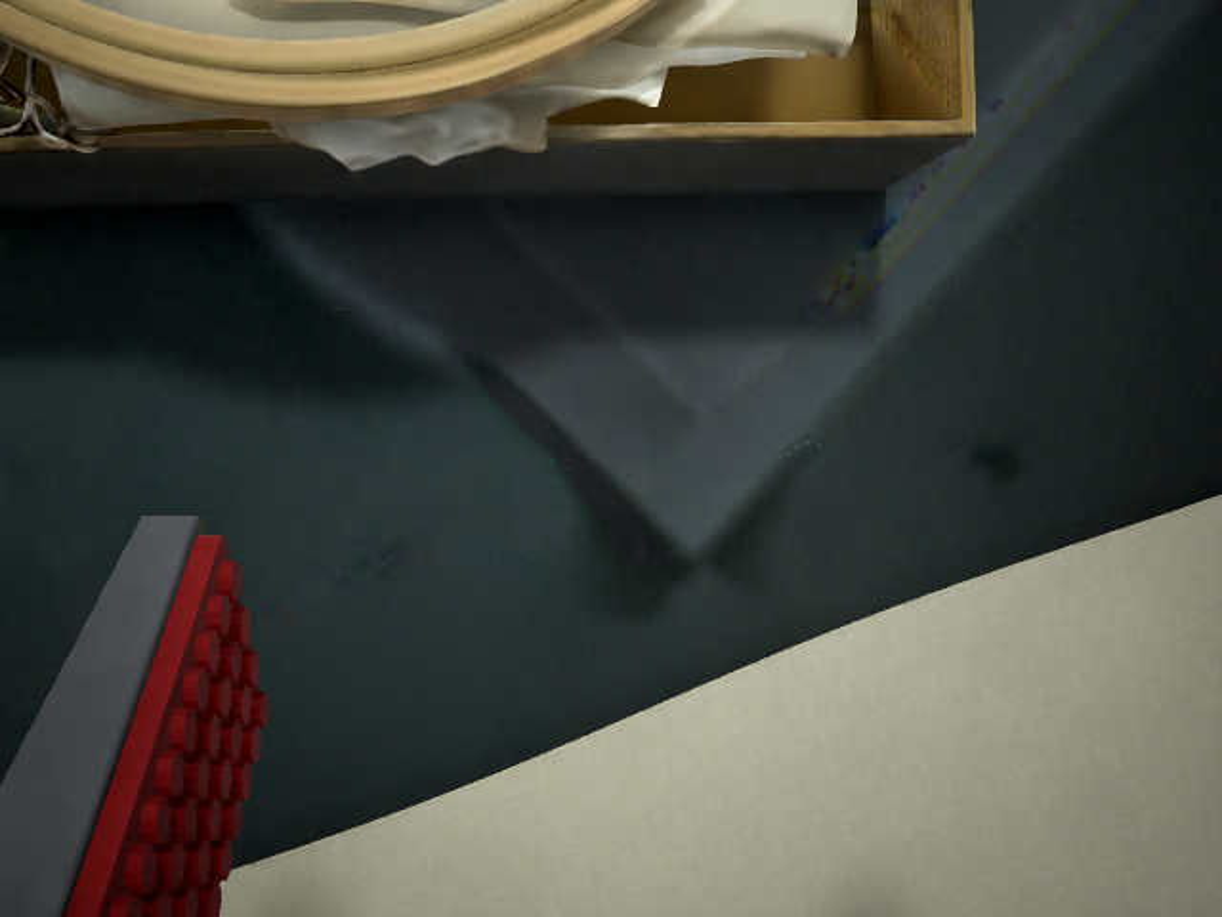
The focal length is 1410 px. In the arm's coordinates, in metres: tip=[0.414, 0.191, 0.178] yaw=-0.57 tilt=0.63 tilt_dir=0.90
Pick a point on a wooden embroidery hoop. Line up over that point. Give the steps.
Wooden embroidery hoop: pixel (359, 86)
Where the gripper would land: (631, 460)
Offset right in the picture ≈ -0.040 m
Offset up in the picture ≈ 0.049 m
Picture right, in the arm's axes = (cos(yaw), sin(yaw)) = (cos(-0.57), sin(-0.57)) = (0.842, -0.540)
Picture up, in the arm's axes = (-sin(yaw), cos(yaw)) = (0.540, 0.842)
Move = offset right × picture right + offset up × picture up = -0.040 × (0.842, -0.540) + 0.049 × (0.540, 0.842) = (-0.007, 0.063) m
Target = tip + move = (0.414, 0.191) + (-0.007, 0.063) = (0.407, 0.254) m
Length of the move = √((-0.007)² + 0.063²) = 0.063 m
Already lined up (within 0.02 m)? 0.063 ≥ 0.02, so no
